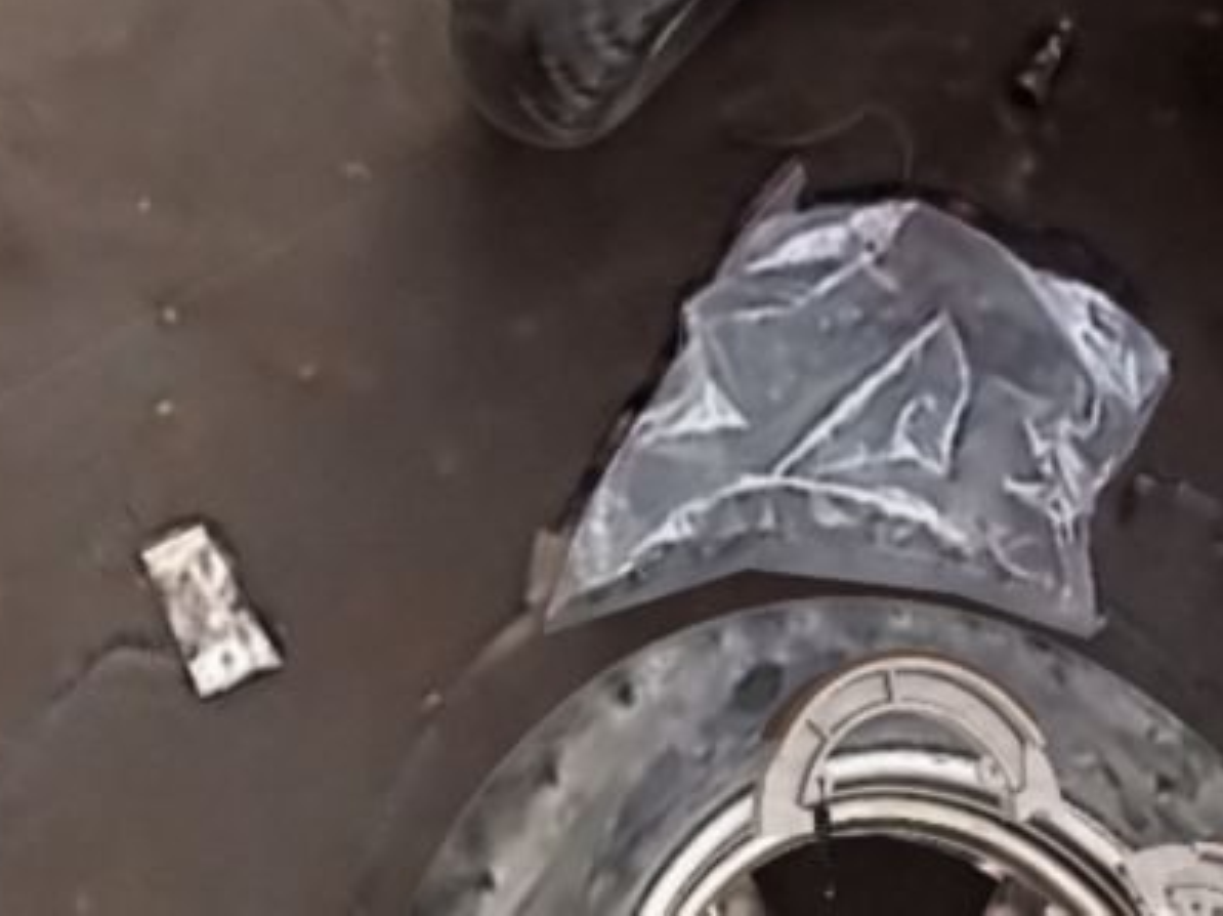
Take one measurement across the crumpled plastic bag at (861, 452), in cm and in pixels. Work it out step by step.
Actual size ≈ 22.4 cm
Edges: (654, 392), (1087, 518)
Apparent size = sqrt((1087 - 654)^2 + (518 - 392)^2) = 451 px
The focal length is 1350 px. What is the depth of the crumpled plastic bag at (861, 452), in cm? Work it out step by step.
Depth = focal length * actual size / apparent size = 1350 * 22.4 / 451 = 67.1 cm
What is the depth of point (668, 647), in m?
0.541
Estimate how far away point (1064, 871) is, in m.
0.553
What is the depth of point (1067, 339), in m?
0.695
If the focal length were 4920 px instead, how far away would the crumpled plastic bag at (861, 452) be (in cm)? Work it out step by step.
Depth = focal length * actual size / apparent size = 4920 * 22.4 / 451 = 244.4 cm
